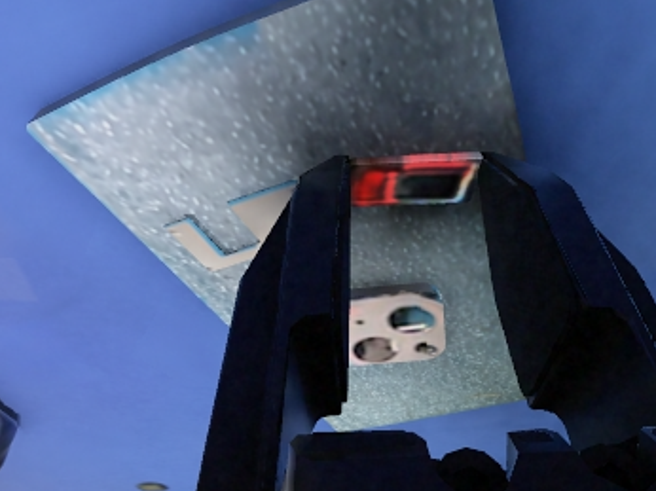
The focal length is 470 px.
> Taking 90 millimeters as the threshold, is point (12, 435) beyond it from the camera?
Yes.
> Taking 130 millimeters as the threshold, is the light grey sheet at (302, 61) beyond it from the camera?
No.
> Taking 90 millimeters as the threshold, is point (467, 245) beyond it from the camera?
Yes.
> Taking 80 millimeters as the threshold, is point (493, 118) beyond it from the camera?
Yes.
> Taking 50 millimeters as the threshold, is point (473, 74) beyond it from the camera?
Yes.
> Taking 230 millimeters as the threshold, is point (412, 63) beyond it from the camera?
No.
